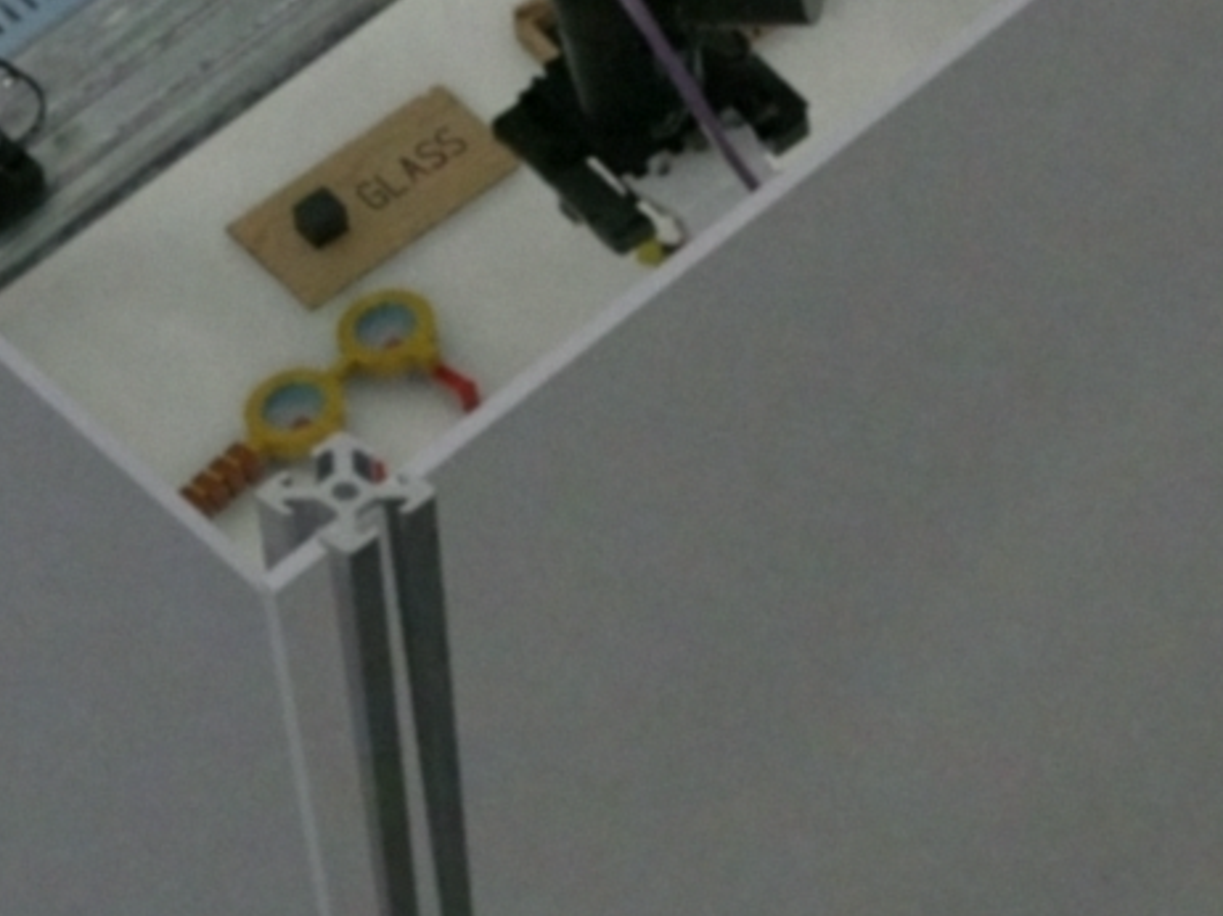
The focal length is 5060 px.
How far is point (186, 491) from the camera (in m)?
2.368
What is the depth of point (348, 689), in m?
1.321
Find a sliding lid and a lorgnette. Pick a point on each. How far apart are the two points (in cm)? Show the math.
Sliding lid: at (348, 197), depth ≈ 248.2 cm
Lorgnette: at (255, 448), depth ≈ 238.2 cm
Difference in the image plane ≈ 12.7 cm
Depth difference = 248.2 − 238.2 = 10.0 cm
Total distance = √(difference in the image plane² + depth difference²) = √(12.7² + 10.0²) = 16.2 cm
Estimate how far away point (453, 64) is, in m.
2.536
